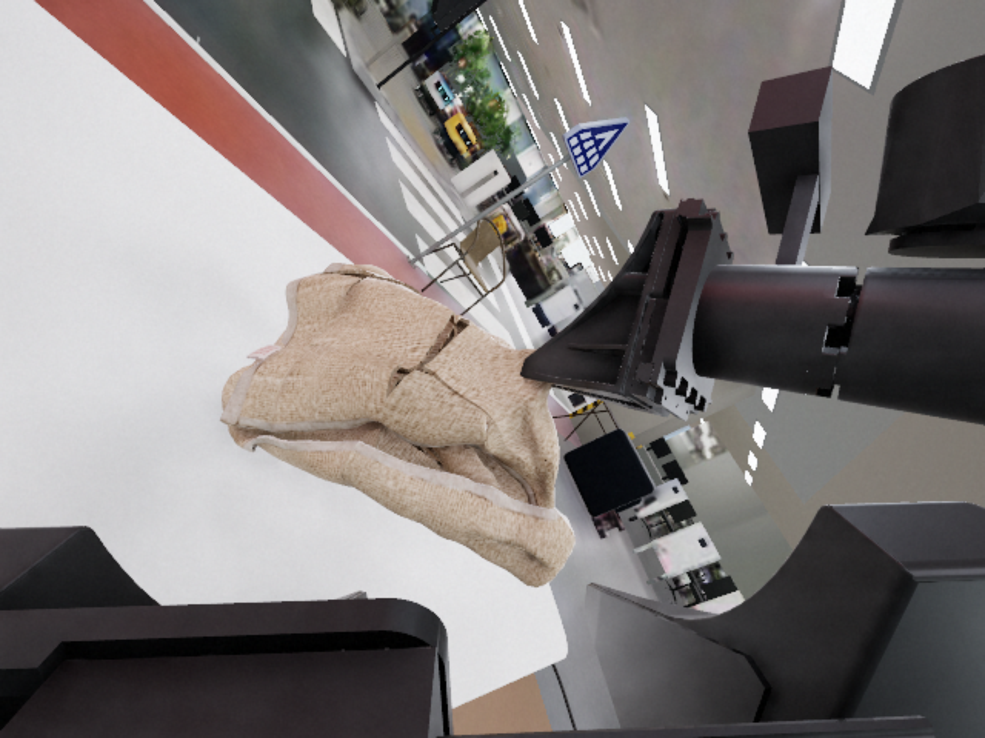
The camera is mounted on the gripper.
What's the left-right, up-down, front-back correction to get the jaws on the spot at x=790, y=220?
14.8 centimetres right / 11.7 centimetres up / 10.0 centimetres forward
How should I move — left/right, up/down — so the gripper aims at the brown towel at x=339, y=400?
8.5 centimetres left / 1.1 centimetres up
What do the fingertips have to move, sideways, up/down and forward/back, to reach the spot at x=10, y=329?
26.9 centimetres left / 5.6 centimetres up / 14.1 centimetres forward
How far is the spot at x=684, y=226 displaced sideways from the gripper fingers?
10.1 centimetres right
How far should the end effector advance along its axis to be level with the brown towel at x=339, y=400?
13.5 centimetres
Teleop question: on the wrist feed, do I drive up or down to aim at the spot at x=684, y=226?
up
